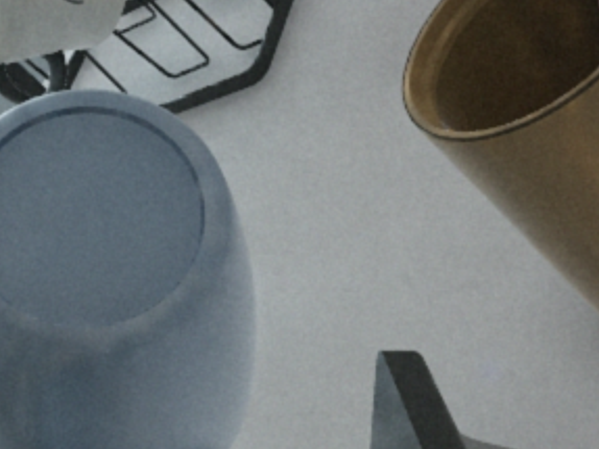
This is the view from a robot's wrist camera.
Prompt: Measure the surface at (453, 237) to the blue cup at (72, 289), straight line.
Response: Approx. 0.323m

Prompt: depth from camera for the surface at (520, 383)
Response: Approx. 0.455m

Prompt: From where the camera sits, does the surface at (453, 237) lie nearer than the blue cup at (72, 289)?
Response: No

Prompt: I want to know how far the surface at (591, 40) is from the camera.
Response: Approx. 0.402m

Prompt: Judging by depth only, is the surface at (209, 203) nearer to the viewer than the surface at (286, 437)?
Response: Yes

